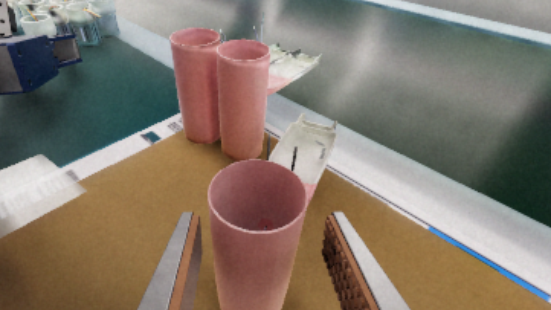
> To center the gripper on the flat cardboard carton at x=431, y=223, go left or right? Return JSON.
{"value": "right"}
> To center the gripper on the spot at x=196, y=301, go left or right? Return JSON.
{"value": "left"}
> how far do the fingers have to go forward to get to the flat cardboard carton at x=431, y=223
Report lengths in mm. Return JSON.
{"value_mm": 76}
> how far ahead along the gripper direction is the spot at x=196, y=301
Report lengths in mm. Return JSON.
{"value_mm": 21}
